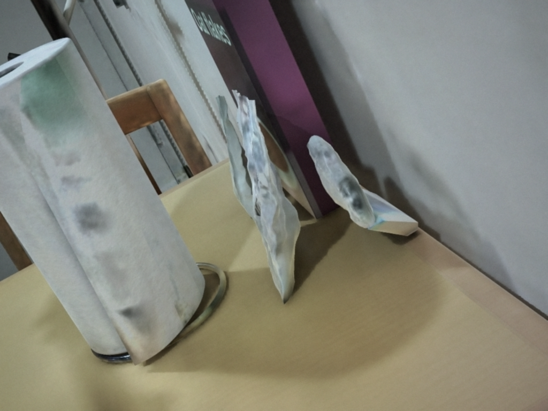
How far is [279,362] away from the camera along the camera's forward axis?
682 mm

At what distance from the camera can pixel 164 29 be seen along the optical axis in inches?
71.66

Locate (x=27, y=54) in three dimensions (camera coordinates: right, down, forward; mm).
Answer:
(-237, -145, 784)

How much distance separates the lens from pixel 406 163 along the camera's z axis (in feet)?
2.513

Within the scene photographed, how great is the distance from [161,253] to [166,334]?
0.248ft

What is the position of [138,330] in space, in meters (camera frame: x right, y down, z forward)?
(-0.125, 0.115, 0.754)

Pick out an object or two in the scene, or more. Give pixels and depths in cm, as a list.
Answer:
- chair (147, 100): 132.9 cm
- paper towel roll (141, 284): 75.2 cm
- crumpled silvery wrapper (281, 229): 74.6 cm

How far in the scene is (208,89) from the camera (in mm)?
1679

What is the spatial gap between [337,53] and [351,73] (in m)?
0.026

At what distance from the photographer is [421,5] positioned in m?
0.560

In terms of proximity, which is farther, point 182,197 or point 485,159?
point 182,197

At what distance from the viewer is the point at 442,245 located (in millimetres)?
736

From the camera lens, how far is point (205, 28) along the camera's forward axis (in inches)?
35.98

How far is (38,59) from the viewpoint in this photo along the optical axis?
71.6 centimetres

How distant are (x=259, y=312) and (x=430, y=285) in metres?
0.169

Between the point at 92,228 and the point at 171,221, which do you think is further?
the point at 171,221

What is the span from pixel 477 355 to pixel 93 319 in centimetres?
37.2

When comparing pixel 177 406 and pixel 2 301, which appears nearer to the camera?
pixel 177 406
